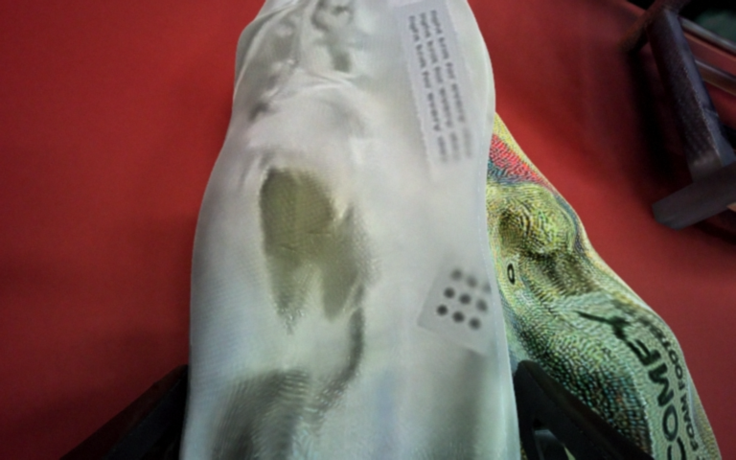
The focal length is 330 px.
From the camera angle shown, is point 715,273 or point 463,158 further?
point 715,273

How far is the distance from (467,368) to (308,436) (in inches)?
1.40

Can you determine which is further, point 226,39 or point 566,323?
point 226,39

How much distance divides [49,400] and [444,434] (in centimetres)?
11.7

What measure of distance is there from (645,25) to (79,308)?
1.446 feet

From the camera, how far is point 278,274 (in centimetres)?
7.9

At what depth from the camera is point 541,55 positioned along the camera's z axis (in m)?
0.274

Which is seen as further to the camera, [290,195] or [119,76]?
[119,76]

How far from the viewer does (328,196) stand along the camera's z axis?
0.250 ft

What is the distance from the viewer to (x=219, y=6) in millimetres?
199

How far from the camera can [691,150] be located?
209 mm

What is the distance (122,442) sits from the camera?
6.6 cm

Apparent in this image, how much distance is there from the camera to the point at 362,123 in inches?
3.56

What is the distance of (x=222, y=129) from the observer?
16.0 cm

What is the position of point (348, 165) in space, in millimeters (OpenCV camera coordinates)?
(-5, -16, 83)

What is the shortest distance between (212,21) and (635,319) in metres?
0.245

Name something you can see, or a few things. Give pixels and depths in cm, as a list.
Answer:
- grey shoe rack [685,75]: 23.4 cm

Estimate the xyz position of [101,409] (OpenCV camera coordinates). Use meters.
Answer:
(-0.082, 0.055, 0.102)
